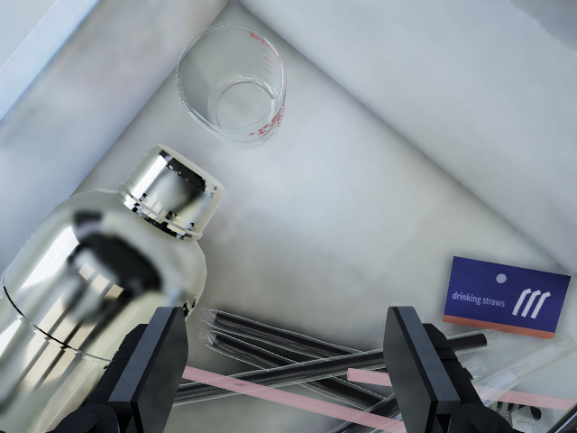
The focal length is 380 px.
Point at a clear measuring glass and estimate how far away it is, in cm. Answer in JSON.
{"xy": [219, 59], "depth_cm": 17.4}
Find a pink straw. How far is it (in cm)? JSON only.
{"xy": [247, 387], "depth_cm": 18.7}
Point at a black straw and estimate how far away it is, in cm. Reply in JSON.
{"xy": [368, 361], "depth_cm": 19.1}
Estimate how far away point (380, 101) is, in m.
0.19
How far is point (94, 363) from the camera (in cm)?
13.9
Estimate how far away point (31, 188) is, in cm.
18.5
